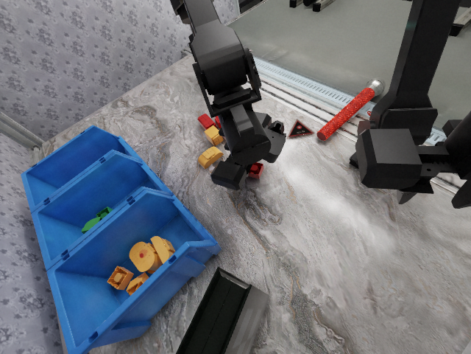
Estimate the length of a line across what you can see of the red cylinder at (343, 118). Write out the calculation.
True span ≈ 22.4 cm
Edge pixels: (321, 140), (383, 79)
Span in pixels = √((383 - 321)² + (140 - 79)²) = 87 px
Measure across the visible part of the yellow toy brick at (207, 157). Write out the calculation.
True span ≈ 6.1 cm
Edge pixels: (200, 164), (218, 149)
Span in pixels = √((218 - 200)² + (164 - 149)²) = 23 px
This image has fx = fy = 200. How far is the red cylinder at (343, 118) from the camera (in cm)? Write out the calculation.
Distance from the camera = focal length × true span / span in pixels = 200 × 22.4 / 87 = 51.5 cm
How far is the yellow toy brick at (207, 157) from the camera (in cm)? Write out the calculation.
Distance from the camera = focal length × true span / span in pixels = 200 × 6.1 / 23 = 53.0 cm
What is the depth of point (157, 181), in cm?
47.1
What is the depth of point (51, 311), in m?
0.41
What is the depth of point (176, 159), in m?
0.57
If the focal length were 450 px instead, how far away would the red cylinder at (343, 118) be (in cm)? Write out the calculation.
Distance from the camera = focal length × true span / span in pixels = 450 × 22.4 / 87 = 115.9 cm
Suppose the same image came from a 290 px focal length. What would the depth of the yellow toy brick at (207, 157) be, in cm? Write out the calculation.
Distance from the camera = focal length × true span / span in pixels = 290 × 6.1 / 23 = 76.9 cm
